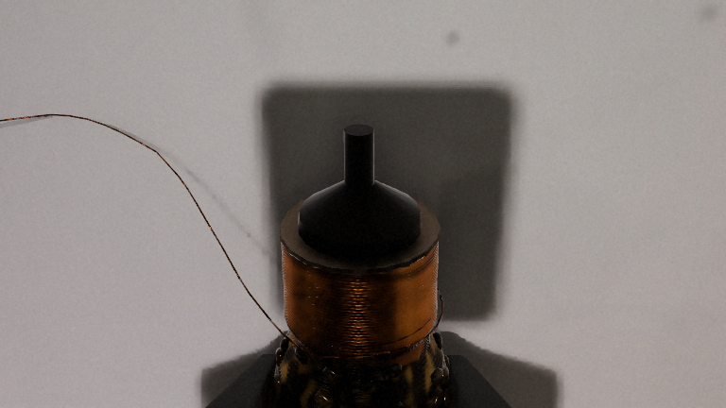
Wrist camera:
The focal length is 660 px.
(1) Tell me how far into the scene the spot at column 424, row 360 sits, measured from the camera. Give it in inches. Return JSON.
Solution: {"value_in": 4}
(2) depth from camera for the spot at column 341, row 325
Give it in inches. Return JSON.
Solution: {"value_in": 3}
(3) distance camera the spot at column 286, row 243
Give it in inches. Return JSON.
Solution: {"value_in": 3}
